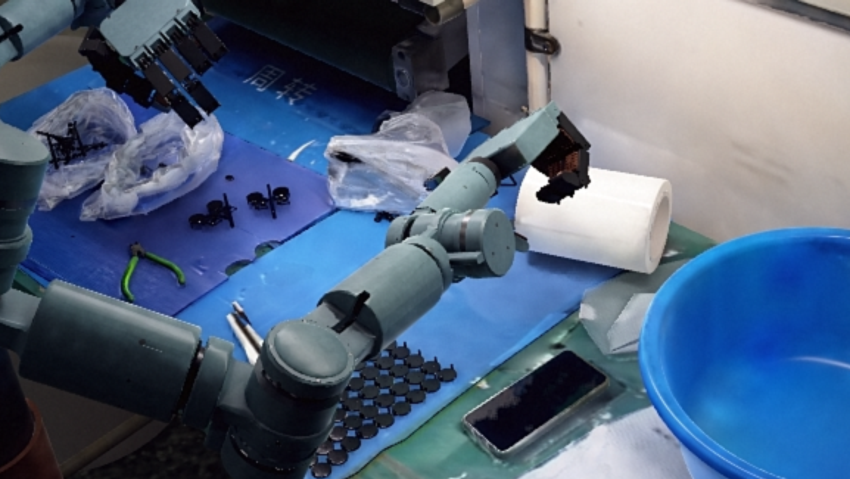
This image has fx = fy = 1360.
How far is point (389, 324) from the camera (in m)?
1.111
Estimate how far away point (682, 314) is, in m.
1.421
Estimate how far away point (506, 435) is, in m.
1.447
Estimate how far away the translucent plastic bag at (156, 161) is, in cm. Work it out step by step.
Physical size ≈ 21.2 cm
Endpoints: (84, 201), (220, 127)
Size in the image = √((220 − 84)² + (201 − 127)²) = 155 px
Depth = focal length × physical size ÷ size in the image = 1360 × 21.2 ÷ 155 = 186.0 cm
